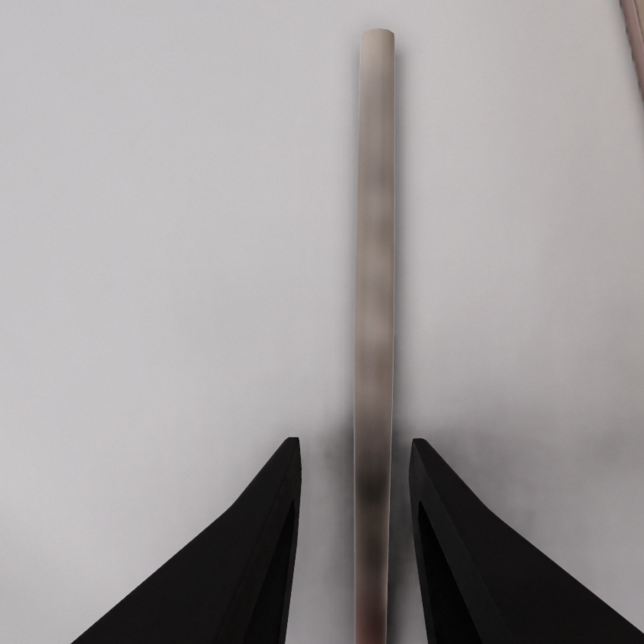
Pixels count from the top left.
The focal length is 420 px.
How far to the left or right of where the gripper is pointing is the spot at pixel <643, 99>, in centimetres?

7.3 cm to the right.

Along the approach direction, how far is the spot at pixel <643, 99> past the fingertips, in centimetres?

The spot at pixel <643, 99>: 4.8 cm.

